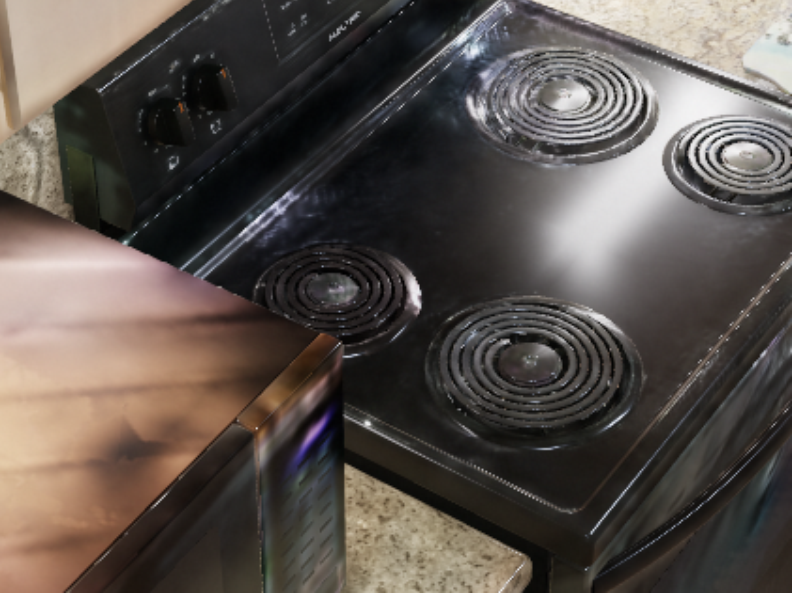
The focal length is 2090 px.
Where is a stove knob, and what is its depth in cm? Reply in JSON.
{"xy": [211, 93], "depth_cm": 219.2}
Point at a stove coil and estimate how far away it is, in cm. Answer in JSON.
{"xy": [335, 294], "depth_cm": 226.2}
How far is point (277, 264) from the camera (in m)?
2.316
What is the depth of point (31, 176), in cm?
218.4
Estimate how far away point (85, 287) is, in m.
1.868
